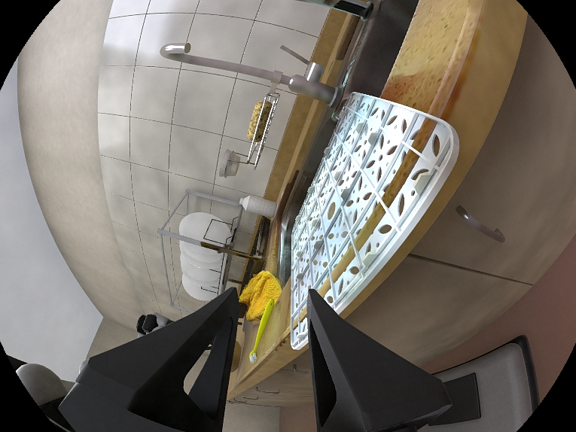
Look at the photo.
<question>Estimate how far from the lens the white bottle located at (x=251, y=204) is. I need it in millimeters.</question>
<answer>I'd estimate 734 millimeters.</answer>
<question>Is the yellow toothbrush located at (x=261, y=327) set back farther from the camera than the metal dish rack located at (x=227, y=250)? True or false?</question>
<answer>False.</answer>
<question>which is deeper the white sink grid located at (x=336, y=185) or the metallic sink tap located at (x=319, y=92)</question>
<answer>The metallic sink tap, I'd say.</answer>
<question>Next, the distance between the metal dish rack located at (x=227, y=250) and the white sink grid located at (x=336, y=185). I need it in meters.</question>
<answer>0.472 meters</answer>
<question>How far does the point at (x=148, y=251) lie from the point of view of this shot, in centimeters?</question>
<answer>The camera is 104.5 centimeters from the point at (x=148, y=251).</answer>
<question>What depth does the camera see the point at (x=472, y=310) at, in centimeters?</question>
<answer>It's roughly 31.3 centimeters from the lens.</answer>
